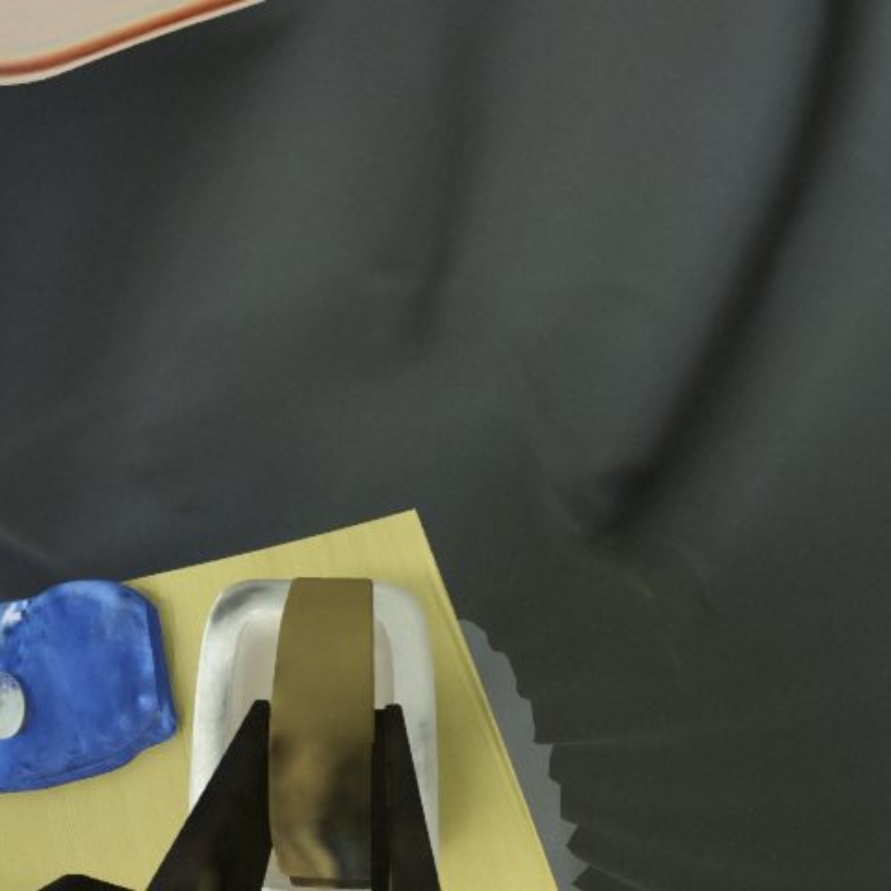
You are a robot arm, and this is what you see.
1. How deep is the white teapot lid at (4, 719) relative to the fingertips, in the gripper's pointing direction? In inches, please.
Approx. 7.0 in
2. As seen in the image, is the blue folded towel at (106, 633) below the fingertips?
No
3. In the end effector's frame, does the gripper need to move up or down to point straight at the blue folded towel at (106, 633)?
Down
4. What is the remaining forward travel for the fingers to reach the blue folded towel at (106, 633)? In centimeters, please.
Approx. 23.5 cm
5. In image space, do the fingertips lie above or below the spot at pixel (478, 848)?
Above
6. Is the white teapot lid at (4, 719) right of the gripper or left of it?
Left
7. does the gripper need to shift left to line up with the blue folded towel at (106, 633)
Yes
